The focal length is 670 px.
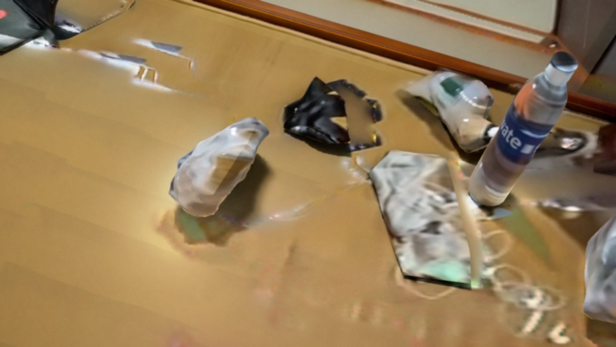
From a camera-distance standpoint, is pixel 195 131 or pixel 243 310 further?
pixel 195 131

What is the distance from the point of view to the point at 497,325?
108.6 cm

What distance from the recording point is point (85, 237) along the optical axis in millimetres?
1109

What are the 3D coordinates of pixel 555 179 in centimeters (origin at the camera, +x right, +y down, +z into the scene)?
(46.3, 1.2, 124.7)

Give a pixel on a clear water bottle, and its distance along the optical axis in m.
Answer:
(520,125), 1.005 m

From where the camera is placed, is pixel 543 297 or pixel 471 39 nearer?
pixel 543 297

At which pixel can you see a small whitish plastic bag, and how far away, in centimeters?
(221, 156), 105.7 centimeters

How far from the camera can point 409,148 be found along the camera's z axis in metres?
1.26

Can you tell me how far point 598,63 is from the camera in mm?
1507

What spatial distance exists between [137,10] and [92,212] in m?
0.48

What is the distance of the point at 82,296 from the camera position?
3.459 feet

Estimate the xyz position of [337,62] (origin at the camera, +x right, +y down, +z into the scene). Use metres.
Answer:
(0.059, -0.225, 1.355)

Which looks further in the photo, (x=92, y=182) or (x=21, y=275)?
(x=92, y=182)

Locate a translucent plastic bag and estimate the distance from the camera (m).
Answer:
(474,132), 1.215 m

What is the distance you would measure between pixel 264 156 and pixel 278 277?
23.9 centimetres

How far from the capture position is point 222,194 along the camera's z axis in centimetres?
107.9

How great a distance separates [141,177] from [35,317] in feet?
0.95

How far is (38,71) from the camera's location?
1.28m

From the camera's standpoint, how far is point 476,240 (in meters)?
1.17

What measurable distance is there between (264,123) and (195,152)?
206 mm
